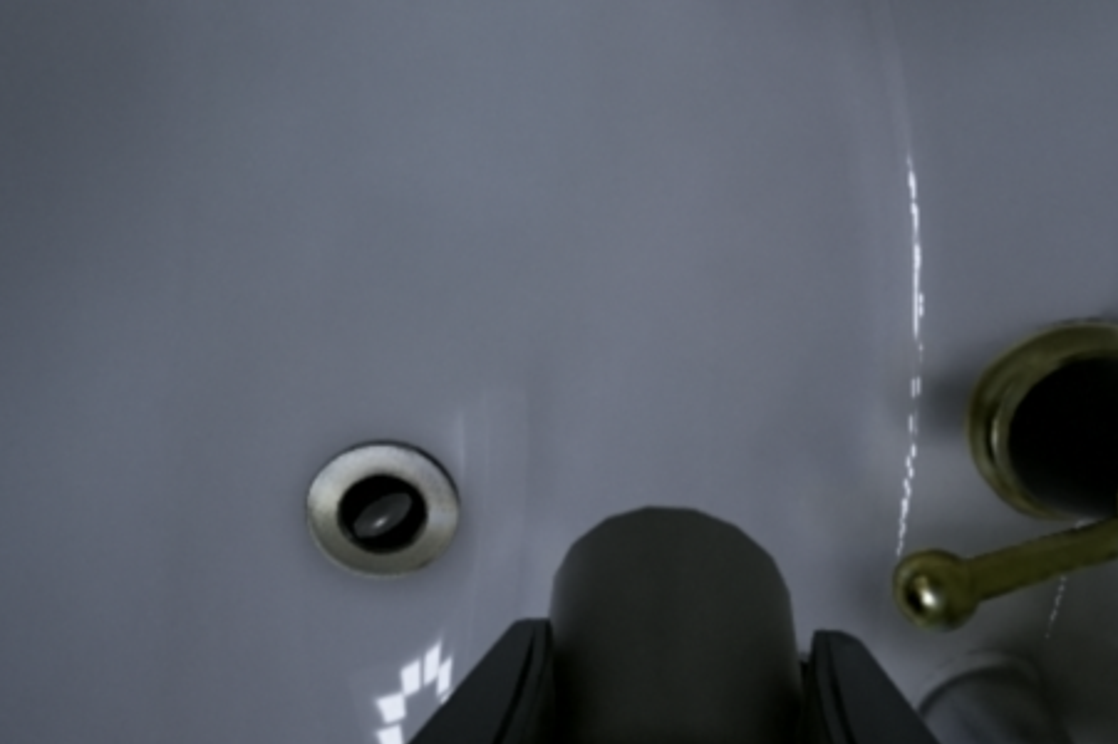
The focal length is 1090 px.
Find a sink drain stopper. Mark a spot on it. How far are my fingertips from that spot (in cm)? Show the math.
Where the fingertips would meet: pixel (672, 687), depth ≈ 9.9 cm
Sink drain stopper: pixel (387, 512), depth ≈ 45.3 cm
Forward = object depth - fingertip depth = 45.3 - 9.9 = 35.4 cm
Right of the fingertips ≈ -11.9 cm
Down from the fingertips ≈ 2.1 cm
Distance = √(forward² + right² + down²) = √(35.4² + (-11.9)² + 2.1²) = 37.4 cm
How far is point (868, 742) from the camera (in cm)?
7.7
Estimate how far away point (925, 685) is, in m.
0.36
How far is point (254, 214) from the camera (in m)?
0.40
